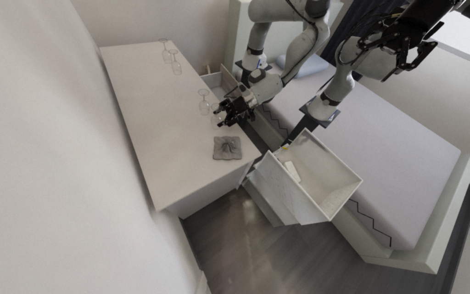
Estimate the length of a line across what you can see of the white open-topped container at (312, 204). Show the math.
Physical size ≈ 40.1 cm
Opposite edges: (283, 202), (332, 151)
Apparent size = sqrt((332 - 283)^2 + (202 - 151)^2) = 71 px
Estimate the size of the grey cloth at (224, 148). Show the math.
Physical size ≈ 13.1 cm
Opposite edges: (213, 148), (240, 148)
Apparent size = 240 - 213 = 27 px
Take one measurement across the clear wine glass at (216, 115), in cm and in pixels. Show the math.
Physical size ≈ 13.5 cm
Opposite edges: (216, 102), (216, 129)
Apparent size = 129 - 102 = 27 px
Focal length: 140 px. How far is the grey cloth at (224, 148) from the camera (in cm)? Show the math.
Distance = focal length * physical size / apparent size = 140 * 13.1 / 27 = 67.9 cm
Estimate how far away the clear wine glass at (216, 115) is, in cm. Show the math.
Distance = focal length * physical size / apparent size = 140 * 13.5 / 27 = 70.0 cm
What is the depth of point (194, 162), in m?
0.620
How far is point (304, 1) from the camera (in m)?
0.679
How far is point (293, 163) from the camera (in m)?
0.978
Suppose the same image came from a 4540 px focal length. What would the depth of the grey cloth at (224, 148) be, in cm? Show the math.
Distance = focal length * physical size / apparent size = 4540 * 13.1 / 27 = 2202.7 cm
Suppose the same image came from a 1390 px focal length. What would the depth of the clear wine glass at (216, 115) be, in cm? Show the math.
Distance = focal length * physical size / apparent size = 1390 * 13.5 / 27 = 695.0 cm
